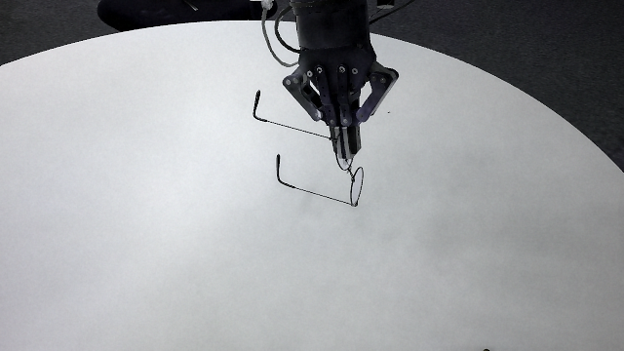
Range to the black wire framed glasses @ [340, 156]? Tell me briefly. Approximately 61.0 cm.
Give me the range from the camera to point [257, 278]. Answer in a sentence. I'd estimate 66.5 cm.
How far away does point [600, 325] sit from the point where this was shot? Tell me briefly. Somewhere near 60.8 cm.
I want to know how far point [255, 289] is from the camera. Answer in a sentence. I'd say 65.3 cm.
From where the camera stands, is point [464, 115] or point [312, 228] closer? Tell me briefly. Looks like point [312, 228].
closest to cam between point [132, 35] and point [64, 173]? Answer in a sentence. Point [64, 173] is nearer.
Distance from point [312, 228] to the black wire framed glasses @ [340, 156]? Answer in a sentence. It comes to 14.6 cm.
